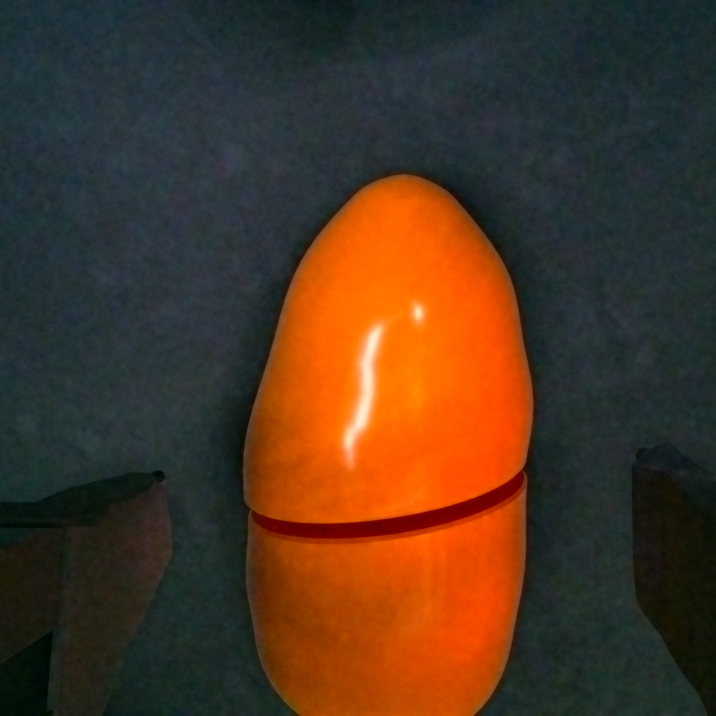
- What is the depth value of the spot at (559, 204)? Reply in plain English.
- About 12.0 cm.
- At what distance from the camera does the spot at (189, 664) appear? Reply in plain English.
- That's 14.7 cm.
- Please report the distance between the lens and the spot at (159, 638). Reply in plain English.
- I'd say 14.5 cm.
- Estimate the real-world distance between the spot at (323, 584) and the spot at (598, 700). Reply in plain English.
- Roughly 7.7 cm.
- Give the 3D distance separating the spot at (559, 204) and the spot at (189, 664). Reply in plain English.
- Around 9.7 cm.
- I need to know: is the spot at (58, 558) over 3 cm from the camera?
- Yes
